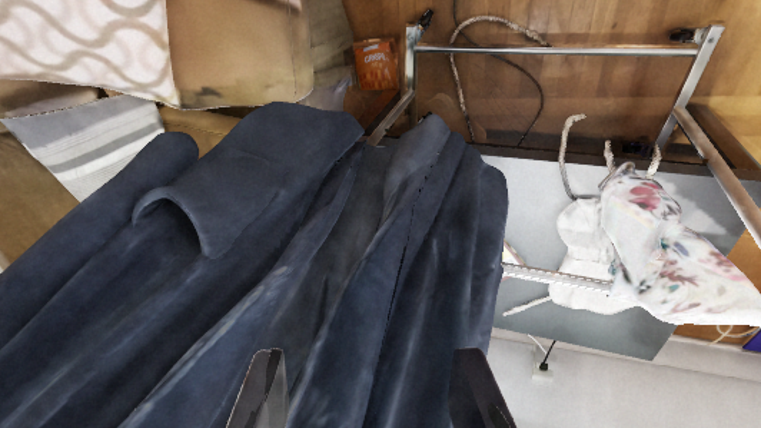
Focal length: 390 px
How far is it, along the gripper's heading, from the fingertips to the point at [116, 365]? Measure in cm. Roughly 20cm
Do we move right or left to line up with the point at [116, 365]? Left
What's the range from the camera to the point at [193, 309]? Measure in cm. Roughly 42cm
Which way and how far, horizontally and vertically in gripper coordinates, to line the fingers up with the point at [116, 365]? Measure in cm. Left 23cm / down 16cm
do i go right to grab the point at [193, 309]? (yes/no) No
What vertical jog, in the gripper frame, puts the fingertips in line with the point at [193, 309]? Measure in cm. Down 15cm
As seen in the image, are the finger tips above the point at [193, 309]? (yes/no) No
